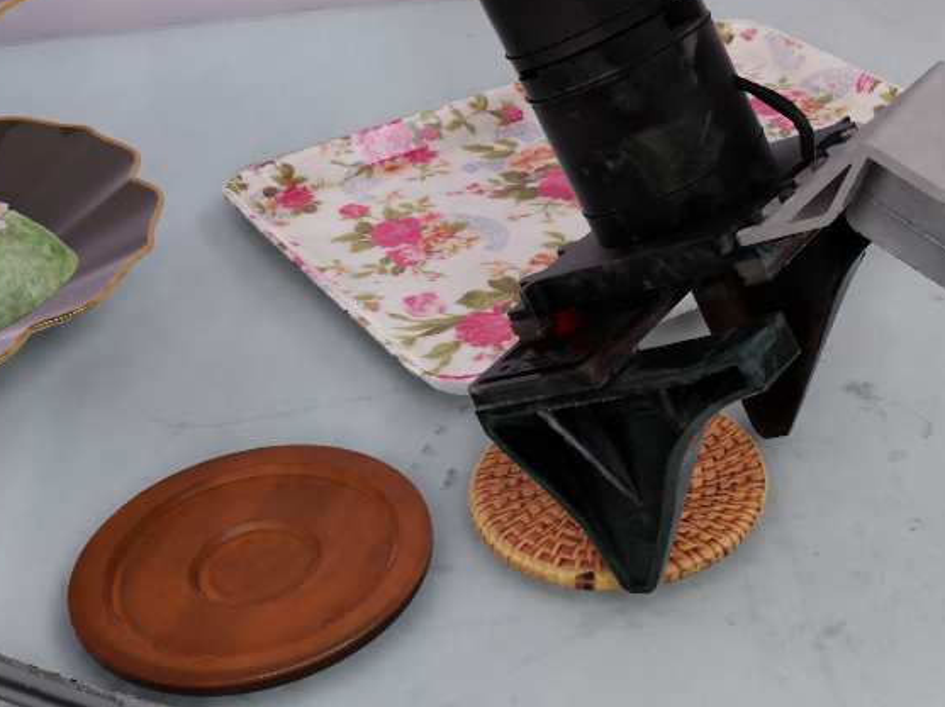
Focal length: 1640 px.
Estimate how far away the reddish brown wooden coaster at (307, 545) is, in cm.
49.3
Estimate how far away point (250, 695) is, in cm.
48.1
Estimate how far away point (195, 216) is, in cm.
73.8
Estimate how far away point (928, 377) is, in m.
0.61
